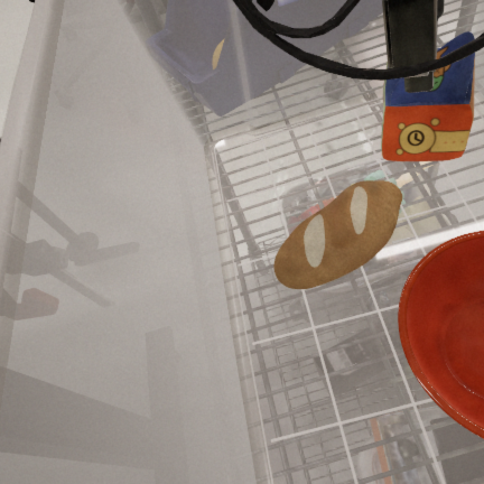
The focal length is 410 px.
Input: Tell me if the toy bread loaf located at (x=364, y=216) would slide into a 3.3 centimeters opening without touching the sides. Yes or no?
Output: no
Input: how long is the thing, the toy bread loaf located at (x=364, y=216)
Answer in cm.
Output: approx. 13.9 centimeters
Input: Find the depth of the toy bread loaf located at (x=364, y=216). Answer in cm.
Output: approx. 35.4 centimeters
